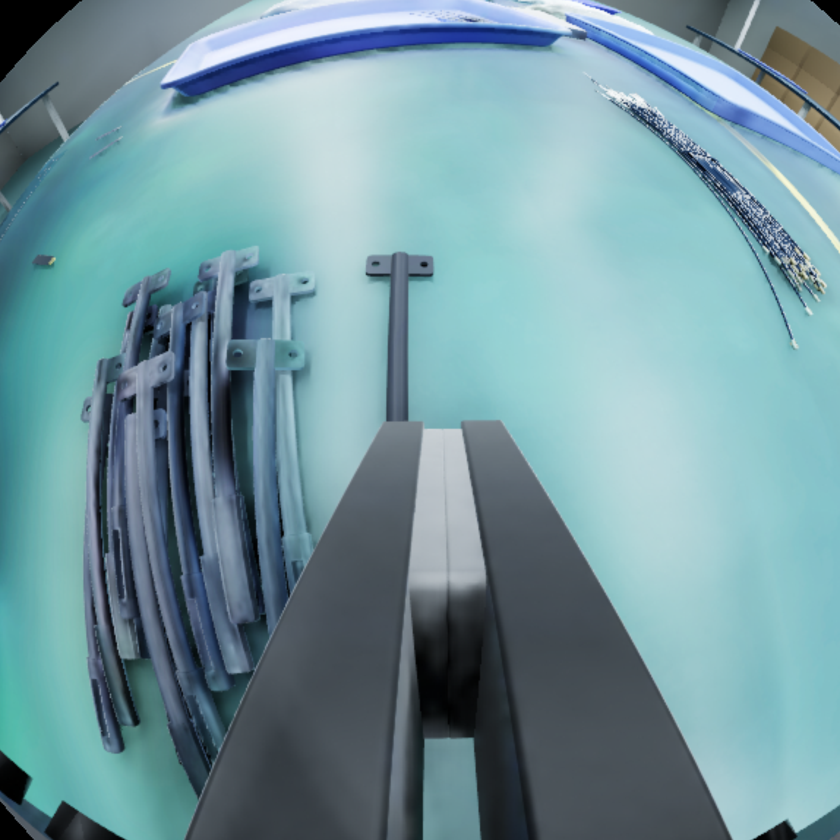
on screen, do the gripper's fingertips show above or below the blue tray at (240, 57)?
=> Below
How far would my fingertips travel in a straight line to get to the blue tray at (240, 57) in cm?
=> Around 30.5 cm
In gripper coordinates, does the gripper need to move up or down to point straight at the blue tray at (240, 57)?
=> Up
